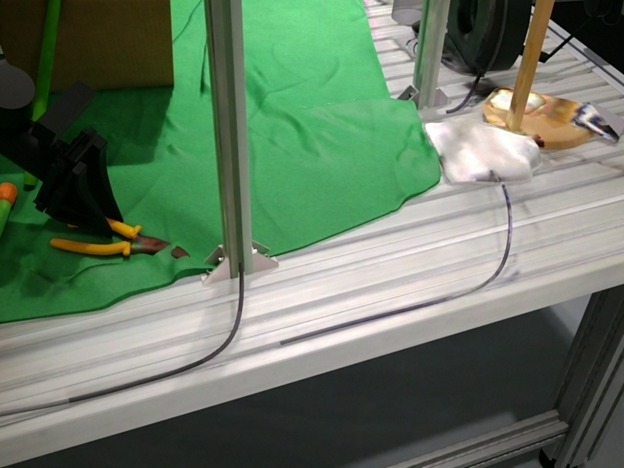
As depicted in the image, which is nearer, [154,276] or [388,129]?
[154,276]

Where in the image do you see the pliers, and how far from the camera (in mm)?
[127, 231], 951 mm

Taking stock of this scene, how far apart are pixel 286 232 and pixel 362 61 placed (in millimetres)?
470

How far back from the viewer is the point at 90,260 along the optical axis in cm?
92.7

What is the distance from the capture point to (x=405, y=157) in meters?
1.099

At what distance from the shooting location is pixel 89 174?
932mm

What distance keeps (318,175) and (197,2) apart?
60.1 centimetres

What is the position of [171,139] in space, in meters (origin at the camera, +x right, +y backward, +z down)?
(-0.213, -1.125, -0.144)

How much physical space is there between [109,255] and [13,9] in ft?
1.263

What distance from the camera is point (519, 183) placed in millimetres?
1077

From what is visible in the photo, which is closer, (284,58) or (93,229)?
(93,229)

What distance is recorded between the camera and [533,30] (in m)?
1.044

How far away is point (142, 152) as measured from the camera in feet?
3.602

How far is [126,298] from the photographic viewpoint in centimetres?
88.9

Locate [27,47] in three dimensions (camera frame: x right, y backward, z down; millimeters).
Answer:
(-424, -1104, -278)

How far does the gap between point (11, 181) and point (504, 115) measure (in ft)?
2.466

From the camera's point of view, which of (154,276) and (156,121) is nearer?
(154,276)

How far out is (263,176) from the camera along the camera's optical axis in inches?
42.00
